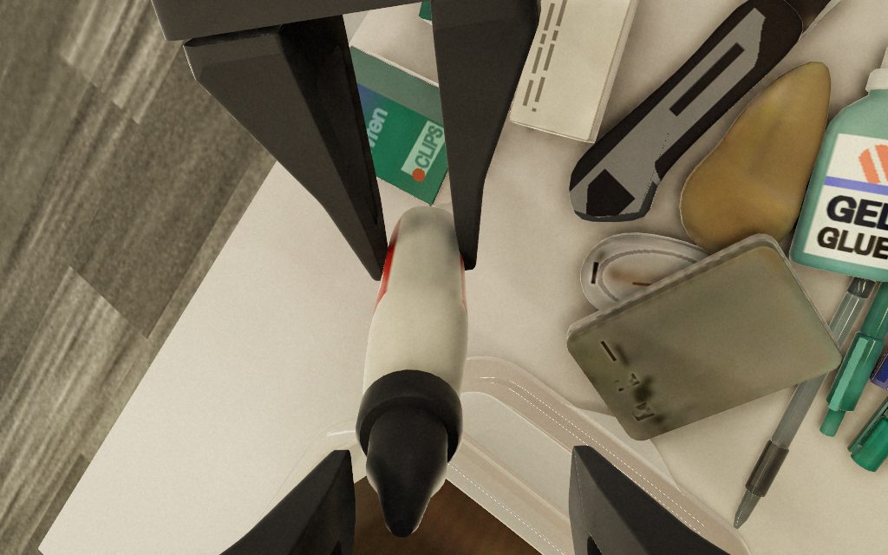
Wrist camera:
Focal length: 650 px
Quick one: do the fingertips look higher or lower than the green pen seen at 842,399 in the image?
Lower
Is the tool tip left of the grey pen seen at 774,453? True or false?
True
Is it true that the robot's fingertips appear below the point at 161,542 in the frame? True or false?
False
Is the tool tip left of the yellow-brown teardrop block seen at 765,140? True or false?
True
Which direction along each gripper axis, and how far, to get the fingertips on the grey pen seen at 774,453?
15.5 cm right, 12.9 cm down and 16.0 cm forward
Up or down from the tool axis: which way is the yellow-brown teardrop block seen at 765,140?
Up
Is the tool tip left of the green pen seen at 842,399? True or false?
True
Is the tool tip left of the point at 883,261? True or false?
True
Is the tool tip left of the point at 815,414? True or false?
True
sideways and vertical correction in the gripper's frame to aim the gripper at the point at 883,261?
18.2 cm right and 3.1 cm down
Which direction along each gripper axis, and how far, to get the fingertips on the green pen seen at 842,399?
17.9 cm right, 9.7 cm down and 15.9 cm forward
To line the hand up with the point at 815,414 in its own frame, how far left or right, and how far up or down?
17.5 cm right and 11.3 cm down
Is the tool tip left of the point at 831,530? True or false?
True
